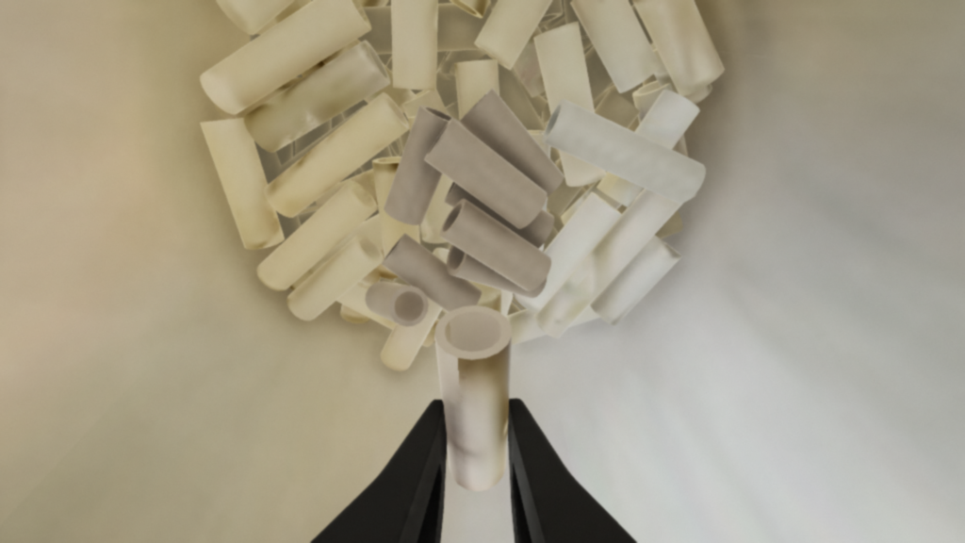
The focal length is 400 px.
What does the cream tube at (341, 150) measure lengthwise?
6.9 cm
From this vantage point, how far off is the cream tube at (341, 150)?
16.3 cm
